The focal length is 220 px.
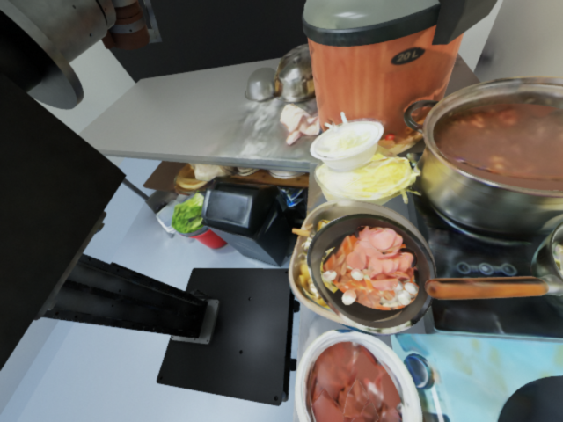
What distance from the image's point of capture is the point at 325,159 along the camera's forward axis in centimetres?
50.3

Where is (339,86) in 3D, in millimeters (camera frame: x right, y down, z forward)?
(142, -303, 529)

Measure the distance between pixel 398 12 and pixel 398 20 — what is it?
1.1 centimetres

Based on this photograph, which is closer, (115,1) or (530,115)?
(115,1)

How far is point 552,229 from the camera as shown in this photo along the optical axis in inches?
14.57

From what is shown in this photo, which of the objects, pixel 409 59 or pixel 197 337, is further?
pixel 197 337

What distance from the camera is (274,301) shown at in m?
0.913

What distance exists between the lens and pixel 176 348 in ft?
3.008

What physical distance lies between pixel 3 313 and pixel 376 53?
2.215 ft

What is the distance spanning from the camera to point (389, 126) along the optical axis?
1.842 feet

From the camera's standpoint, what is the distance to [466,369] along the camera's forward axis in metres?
0.313

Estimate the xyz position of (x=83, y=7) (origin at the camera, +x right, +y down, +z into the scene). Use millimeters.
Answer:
(-294, -301, 322)

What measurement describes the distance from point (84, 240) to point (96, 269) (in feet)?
1.157

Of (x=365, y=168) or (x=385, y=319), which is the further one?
(x=365, y=168)

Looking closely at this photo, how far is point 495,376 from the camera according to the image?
0.301m

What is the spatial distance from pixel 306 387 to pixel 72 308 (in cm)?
56.6

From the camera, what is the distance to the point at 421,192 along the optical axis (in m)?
0.471
